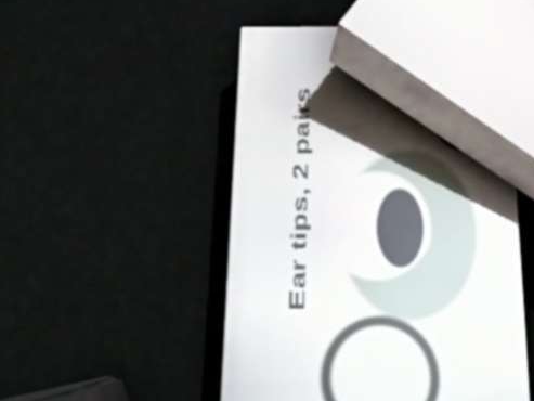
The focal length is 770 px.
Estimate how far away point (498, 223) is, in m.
0.129
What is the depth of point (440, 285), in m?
0.126
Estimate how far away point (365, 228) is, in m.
0.129
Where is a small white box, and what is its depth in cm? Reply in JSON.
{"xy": [372, 288], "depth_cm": 12.6}
